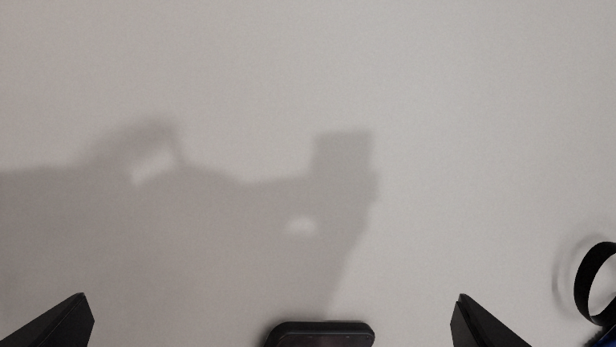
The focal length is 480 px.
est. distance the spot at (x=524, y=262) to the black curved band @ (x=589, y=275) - 5.3 cm
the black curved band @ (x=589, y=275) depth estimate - 36.2 cm
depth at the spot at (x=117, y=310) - 22.3 cm
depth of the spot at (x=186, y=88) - 18.9 cm
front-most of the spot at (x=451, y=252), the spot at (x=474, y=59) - The spot at (x=474, y=59)
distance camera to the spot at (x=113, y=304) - 22.0 cm
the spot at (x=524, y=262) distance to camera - 35.7 cm
